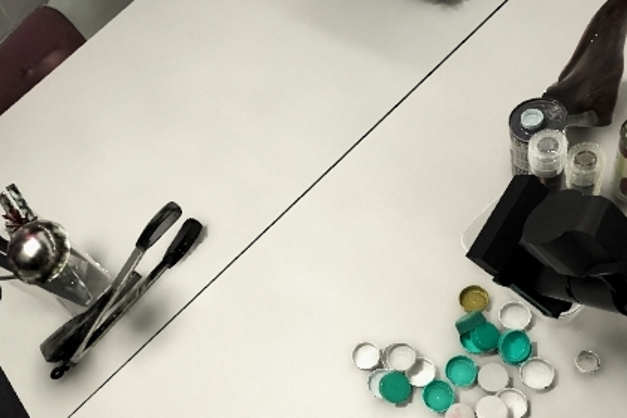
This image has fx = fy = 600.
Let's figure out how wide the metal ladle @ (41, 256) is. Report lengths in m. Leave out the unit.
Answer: 0.084
